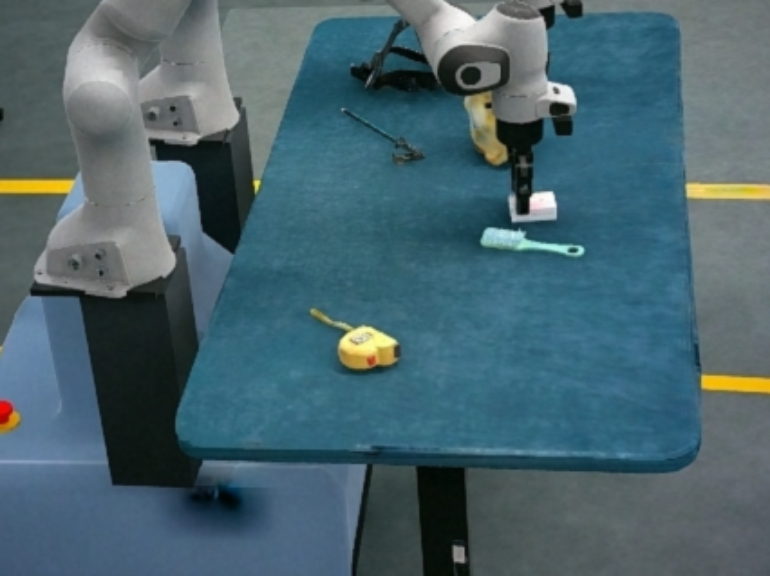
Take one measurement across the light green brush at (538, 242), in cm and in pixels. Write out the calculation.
Actual size ≈ 15.9 cm
Endpoints: (483, 236), (583, 248)
Size in pixels = √((583 − 483)² + (248 − 236)²) = 101 px
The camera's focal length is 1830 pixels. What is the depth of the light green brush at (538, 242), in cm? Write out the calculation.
Depth = focal length × actual size ÷ size in pixels = 1830 × 15.9 ÷ 101 = 288.1 cm
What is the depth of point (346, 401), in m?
2.559
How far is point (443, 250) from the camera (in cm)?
289.1
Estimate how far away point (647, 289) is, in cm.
275.0
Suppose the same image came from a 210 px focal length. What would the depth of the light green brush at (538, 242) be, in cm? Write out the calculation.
Depth = focal length × actual size ÷ size in pixels = 210 × 15.9 ÷ 101 = 33.1 cm
